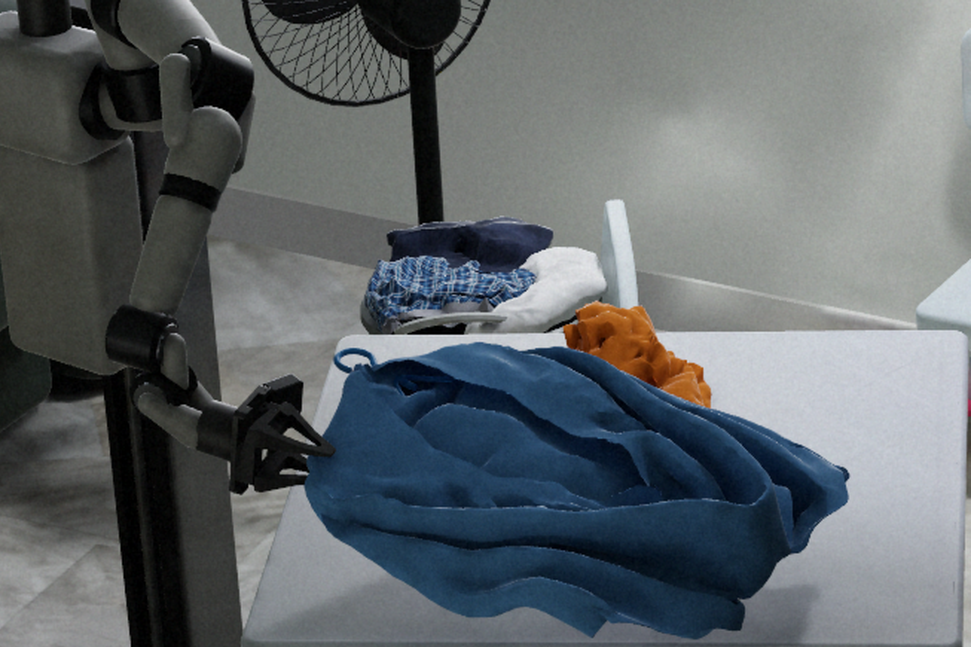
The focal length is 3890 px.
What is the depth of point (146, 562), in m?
4.815
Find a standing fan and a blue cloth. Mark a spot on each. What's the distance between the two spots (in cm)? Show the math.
Standing fan: pixel (397, 29), depth ≈ 545.8 cm
Blue cloth: pixel (602, 536), depth ≈ 391.0 cm
Gap in the image plane ≈ 70.0 cm
Depth gap = 545.8 - 391.0 = 154.8 cm
Straight-line distance = sqrt(gap in the image plane^2 + depth gap^2) = sqrt(70.0^2 + 154.8^2) = 169.9 cm
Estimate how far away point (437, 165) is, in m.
5.599
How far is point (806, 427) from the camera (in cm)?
447.2
